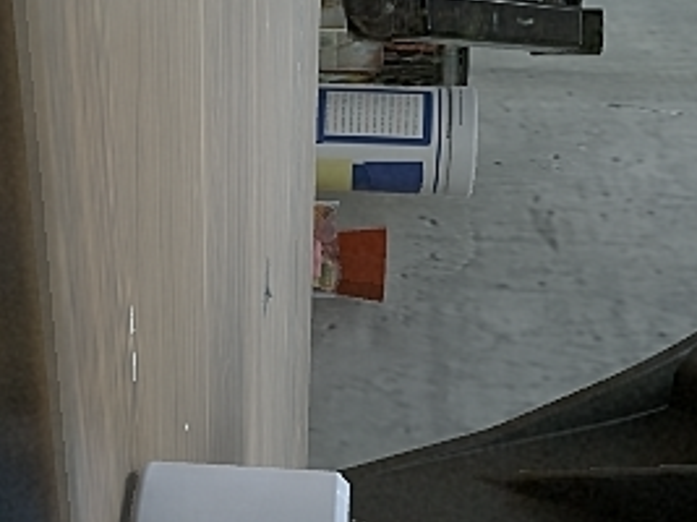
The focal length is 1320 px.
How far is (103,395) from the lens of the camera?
0.480 ft

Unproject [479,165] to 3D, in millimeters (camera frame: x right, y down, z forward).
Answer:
(163, -120, 1686)

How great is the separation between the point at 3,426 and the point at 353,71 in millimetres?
1338

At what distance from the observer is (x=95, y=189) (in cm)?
13.7

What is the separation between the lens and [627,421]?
24.2cm

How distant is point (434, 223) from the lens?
154.5cm

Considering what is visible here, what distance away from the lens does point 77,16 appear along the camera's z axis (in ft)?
0.406

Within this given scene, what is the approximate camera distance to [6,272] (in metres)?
0.118

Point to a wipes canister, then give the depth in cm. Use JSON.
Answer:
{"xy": [432, 144], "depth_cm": 123.1}

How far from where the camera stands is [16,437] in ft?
0.418

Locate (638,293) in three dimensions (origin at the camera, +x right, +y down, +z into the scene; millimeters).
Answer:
(305, 35, 1426)

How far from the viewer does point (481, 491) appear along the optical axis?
22.4 cm
